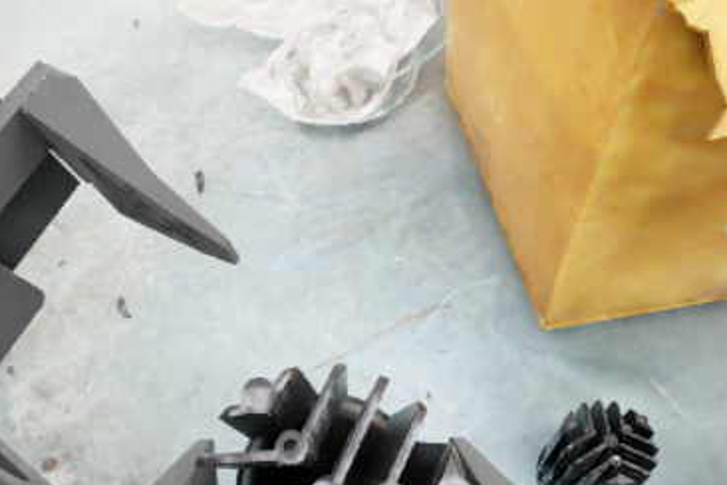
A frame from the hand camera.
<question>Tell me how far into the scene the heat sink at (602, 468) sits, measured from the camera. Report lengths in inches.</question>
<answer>I'd say 11.0 inches.</answer>
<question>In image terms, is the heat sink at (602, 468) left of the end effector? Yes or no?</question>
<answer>No</answer>
